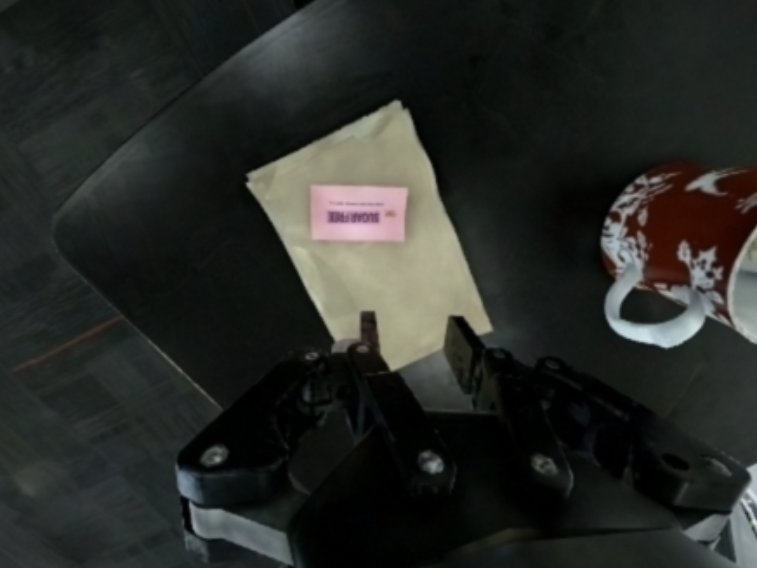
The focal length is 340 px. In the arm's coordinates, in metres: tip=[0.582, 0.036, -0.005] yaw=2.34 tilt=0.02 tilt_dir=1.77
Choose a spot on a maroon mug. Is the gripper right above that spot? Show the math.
Maroon mug: at (674, 231)
Spot straight below the gripper: (392, 284)
Error right in the picture ≈ 0.150 m
Error up in the picture ≈ 0.058 m
Picture right, in the arm's axes = (cos(yaw), sin(yaw)) = (cos(2.34), sin(2.34)) = (-0.696, 0.718)
Picture up, in the arm's axes = (-sin(yaw), cos(yaw)) = (-0.718, -0.696)
Move = error right · picture right + error up · picture up = 0.150 · (-0.696, 0.718) + 0.058 · (-0.718, -0.696) = (-0.146, 0.067) m
Target = tip + move = (0.582, 0.036) + (-0.146, 0.067) = (0.436, 0.103) m
Length of the move = √((-0.146)² + 0.067²) = 0.161 m
Lined up (within 0.02 m)? 0.161 ≥ 0.02, so no
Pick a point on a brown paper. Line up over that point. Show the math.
Brown paper: at (427, 275)
Spot straight below the gripper: (392, 284)
Error right in the picture ≈ 0.025 m
Error up in the picture ≈ 0.008 m
Picture right, in the arm's axes = (cos(yaw), sin(yaw)) = (cos(2.34), sin(2.34)) = (-0.696, 0.718)
Picture up, in the arm's axes = (-sin(yaw), cos(yaw)) = (-0.718, -0.696)
Move = error right · picture right + error up · picture up = 0.025 · (-0.696, 0.718) + 0.008 · (-0.718, -0.696) = (-0.023, 0.012) m
Target = tip + move = (0.582, 0.036) + (-0.023, 0.012) = (0.559, 0.048) m
Length of the move = √((-0.023)² + 0.012²) = 0.026 m
Lined up already (within 0.02 m)? 0.026 ≥ 0.02, so no
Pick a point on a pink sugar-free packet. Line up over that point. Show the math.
Pink sugar-free packet: at (374, 204)
Spot straight below the gripper: (392, 284)
Error right in the picture ≈ -0.019 m
Error up in the picture ≈ 0.056 m
Picture right, in the arm's axes = (cos(yaw), sin(yaw)) = (cos(2.34), sin(2.34)) = (-0.696, 0.718)
Picture up, in the arm's axes = (-sin(yaw), cos(yaw)) = (-0.718, -0.696)
Move = error right · picture right + error up · picture up = -0.019 · (-0.696, 0.718) + 0.056 · (-0.718, -0.696) = (-0.027, -0.053) m
Target = tip + move = (0.582, 0.036) + (-0.027, -0.053) = (0.555, -0.017) m
Length of the move = √((-0.027)² + (-0.053)²) = 0.059 m
Lined up already (within 0.02 m)? 0.059 ≥ 0.02, so no
